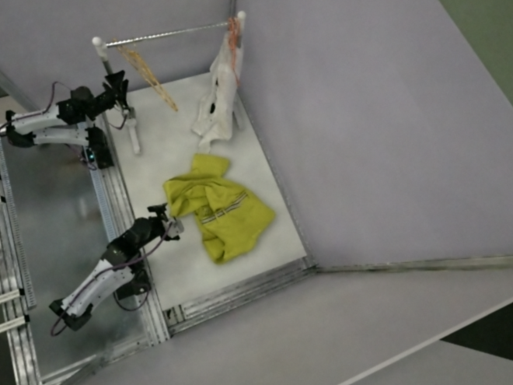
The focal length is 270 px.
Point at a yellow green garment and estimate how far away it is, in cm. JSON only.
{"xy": [235, 235], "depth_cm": 122.1}
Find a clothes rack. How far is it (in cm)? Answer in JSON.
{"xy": [99, 46], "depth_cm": 93.9}
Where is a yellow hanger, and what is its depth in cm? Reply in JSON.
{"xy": [134, 54], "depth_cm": 105.2}
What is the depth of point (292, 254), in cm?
129.4
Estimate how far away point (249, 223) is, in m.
1.252
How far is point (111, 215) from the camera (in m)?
1.274
